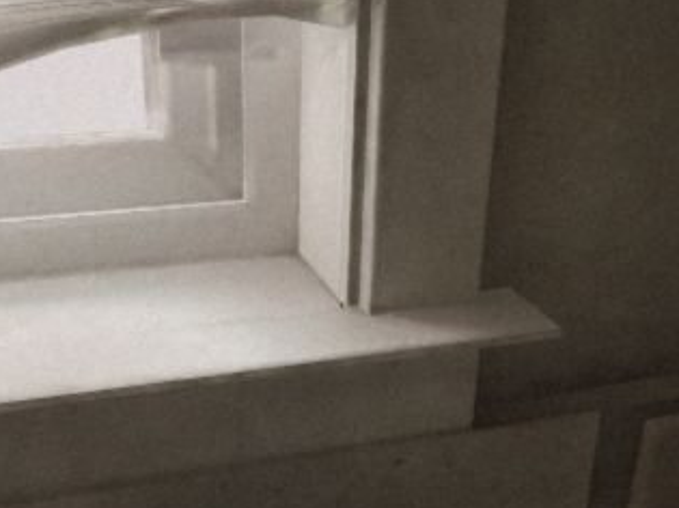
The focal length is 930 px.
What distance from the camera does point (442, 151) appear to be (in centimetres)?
38.5

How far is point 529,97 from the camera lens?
413 millimetres

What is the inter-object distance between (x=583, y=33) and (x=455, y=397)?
0.561 ft

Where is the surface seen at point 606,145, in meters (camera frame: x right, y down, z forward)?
(0.122, -0.050, 0.436)

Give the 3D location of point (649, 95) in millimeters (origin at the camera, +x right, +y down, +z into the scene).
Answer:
(141, -72, 434)

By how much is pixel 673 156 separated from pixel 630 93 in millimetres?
43

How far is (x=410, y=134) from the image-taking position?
1.237 ft

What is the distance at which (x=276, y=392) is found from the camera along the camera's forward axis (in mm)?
401

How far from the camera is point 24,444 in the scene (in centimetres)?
37.0

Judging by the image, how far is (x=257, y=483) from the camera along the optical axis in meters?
0.414

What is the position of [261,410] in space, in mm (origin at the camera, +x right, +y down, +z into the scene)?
(-34, 68, 401)

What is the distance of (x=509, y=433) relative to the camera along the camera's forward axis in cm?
45.2

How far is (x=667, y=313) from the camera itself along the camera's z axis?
0.487 meters

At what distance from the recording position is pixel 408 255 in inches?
15.62

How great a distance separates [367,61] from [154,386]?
0.152 meters
